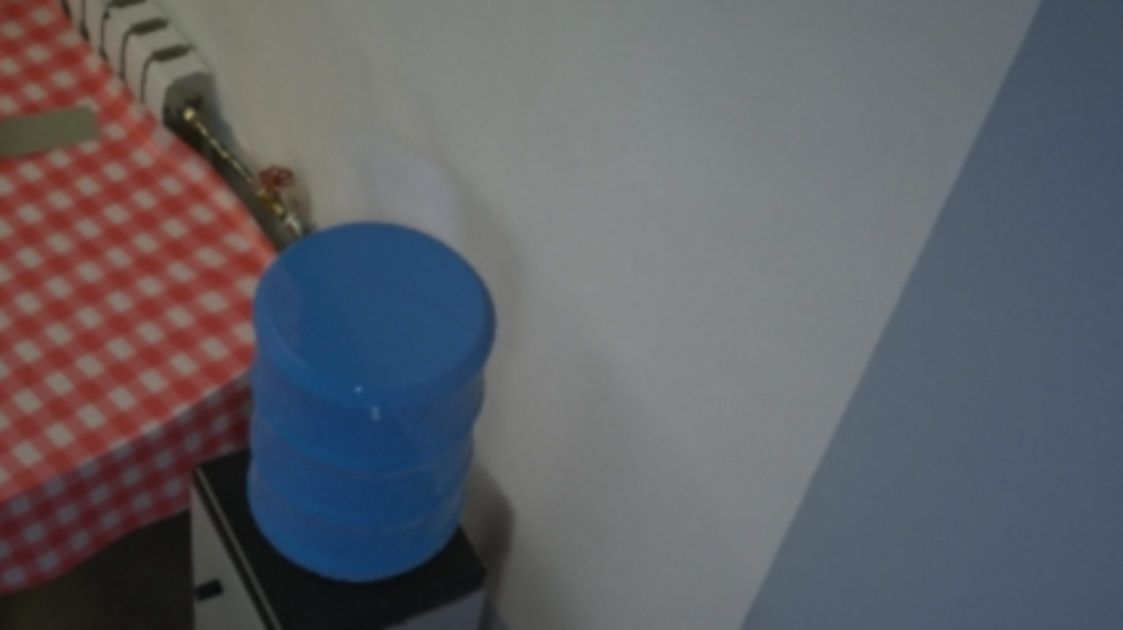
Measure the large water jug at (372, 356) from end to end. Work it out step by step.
Real span ≈ 44.1 cm
Edge pixels: (364, 582), (378, 223)
Span in pixels = √((378 − 364)² + (582 − 223)²) = 359 px
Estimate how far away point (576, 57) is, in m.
1.770
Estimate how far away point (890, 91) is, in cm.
140.0
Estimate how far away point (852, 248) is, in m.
1.519
